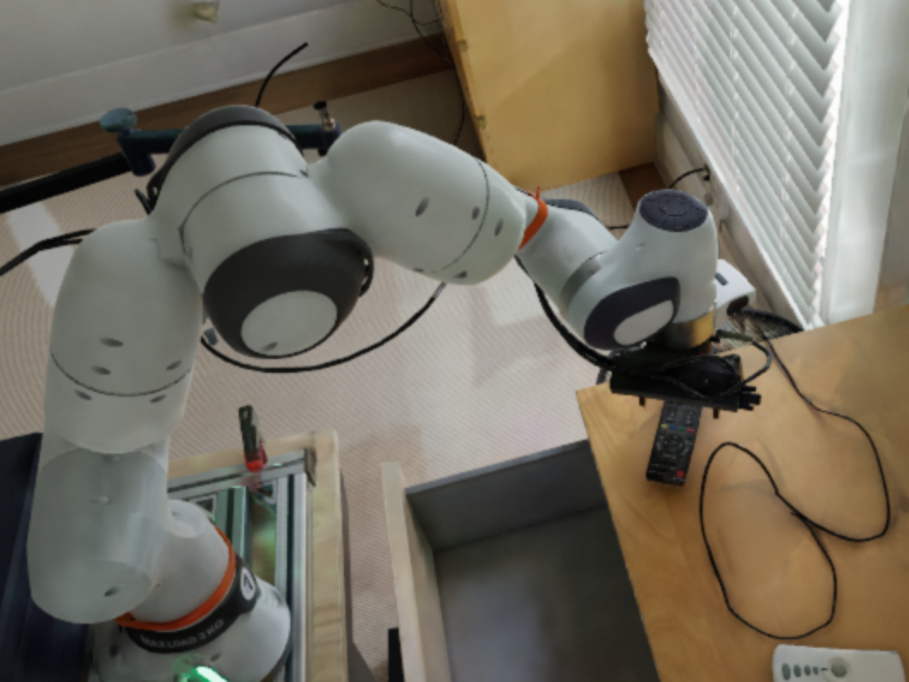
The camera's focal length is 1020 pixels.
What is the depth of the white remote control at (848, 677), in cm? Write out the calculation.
True size ≈ 12.9 cm
Endpoints: (773, 677), (903, 677)
Size in pixels = 903 - 773 = 130 px
Depth = focal length · true size / size in pixels = 1020 · 12.9 / 130 = 101.2 cm
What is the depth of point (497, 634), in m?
1.377
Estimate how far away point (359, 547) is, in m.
2.081
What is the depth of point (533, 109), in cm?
255.0
